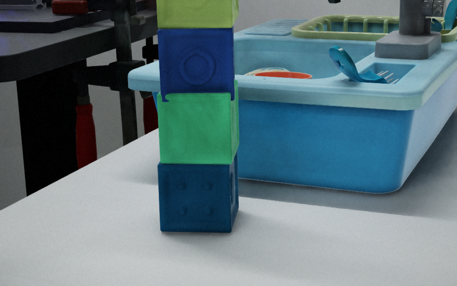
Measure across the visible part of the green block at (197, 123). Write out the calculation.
Actual size ≈ 5.3 cm
Edges: (197, 93), (199, 163)
Size in pixels = √((199 − 197)² + (163 − 93)²) = 70 px
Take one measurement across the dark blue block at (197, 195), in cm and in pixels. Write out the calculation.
Actual size ≈ 5.4 cm
Edges: (197, 164), (199, 232)
Size in pixels = √((199 − 197)² + (232 − 164)²) = 68 px
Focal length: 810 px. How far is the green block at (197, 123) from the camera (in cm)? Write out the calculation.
Depth = focal length × actual size / size in pixels = 810 × 5.3 / 70 = 61.3 cm
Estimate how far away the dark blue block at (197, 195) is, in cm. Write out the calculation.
Depth = focal length × actual size / size in pixels = 810 × 5.4 / 68 = 64.3 cm
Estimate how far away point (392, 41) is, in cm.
76.3
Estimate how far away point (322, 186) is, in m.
0.699
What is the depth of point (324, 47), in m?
0.873
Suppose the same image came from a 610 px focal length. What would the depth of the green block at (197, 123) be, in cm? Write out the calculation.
Depth = focal length × actual size / size in pixels = 610 × 5.3 / 70 = 46.2 cm
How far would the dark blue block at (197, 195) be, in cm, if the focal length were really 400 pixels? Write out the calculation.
Depth = focal length × actual size / size in pixels = 400 × 5.4 / 68 = 31.8 cm
